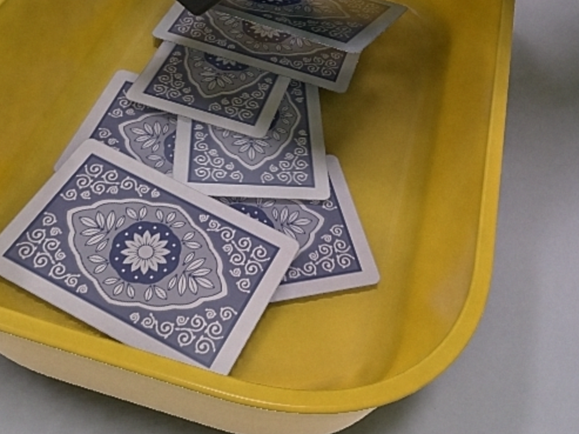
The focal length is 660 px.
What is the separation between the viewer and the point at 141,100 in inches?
10.01

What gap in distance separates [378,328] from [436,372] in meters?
0.07

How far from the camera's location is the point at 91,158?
0.23 m

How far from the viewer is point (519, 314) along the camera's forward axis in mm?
234

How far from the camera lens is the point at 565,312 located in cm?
23.7

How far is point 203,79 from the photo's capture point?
10.48 inches

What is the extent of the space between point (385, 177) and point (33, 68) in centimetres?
13.5

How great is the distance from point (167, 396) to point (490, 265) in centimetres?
9.0

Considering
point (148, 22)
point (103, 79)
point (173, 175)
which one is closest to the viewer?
point (173, 175)

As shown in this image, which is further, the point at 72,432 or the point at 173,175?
the point at 173,175

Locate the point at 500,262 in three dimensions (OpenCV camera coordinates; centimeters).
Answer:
(7.9, 1.7, 24.5)

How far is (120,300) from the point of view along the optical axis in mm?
208

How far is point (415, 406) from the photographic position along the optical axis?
0.21 metres

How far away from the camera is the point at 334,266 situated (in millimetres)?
227

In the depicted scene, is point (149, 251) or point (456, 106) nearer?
point (149, 251)

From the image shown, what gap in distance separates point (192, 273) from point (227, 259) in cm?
1.2

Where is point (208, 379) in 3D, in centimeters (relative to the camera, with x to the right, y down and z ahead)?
(-1.7, 3.5, 14.5)
